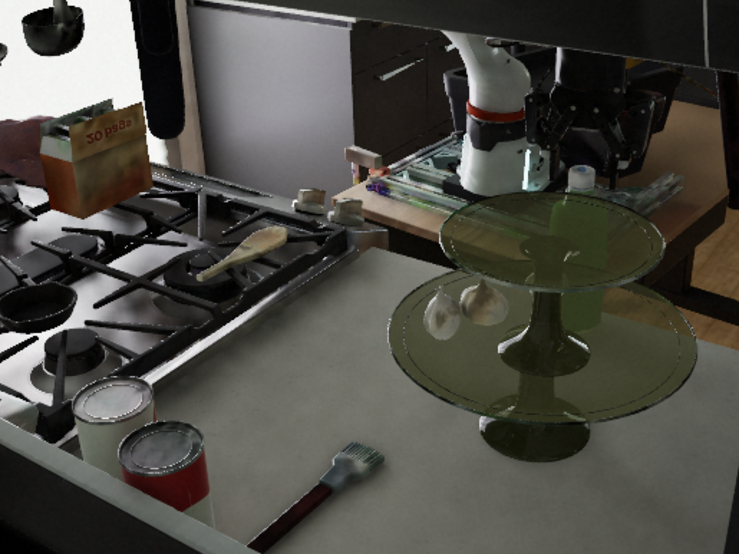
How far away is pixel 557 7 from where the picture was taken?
402 millimetres

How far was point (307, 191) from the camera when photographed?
146.6 cm

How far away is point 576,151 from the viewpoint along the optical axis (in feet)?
6.25

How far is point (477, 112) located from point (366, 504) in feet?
3.22

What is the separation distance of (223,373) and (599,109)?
1.706ft

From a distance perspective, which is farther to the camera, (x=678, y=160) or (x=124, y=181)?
(x=678, y=160)

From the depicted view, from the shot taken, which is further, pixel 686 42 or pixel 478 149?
pixel 478 149

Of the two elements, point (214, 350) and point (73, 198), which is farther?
point (73, 198)

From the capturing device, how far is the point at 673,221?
5.944 ft

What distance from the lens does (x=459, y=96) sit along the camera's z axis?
2004mm

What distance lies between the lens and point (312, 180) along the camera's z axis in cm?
299.4

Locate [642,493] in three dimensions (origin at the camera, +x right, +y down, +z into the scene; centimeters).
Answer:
(26.1, 20.6, 93.1)

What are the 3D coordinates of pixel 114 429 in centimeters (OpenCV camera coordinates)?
(-22.8, 13.6, 87.9)

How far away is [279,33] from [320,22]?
5.14 inches

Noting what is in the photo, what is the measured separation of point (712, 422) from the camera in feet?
3.35

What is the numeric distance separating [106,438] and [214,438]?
16.6cm

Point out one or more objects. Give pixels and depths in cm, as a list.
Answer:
- cardboard tea box (99, 154): 140.7 cm
- green glass cake stand (604, 249): 88.5 cm
- black elongated strip (164, 79): 94.7 cm

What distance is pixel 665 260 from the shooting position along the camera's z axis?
2.12 metres
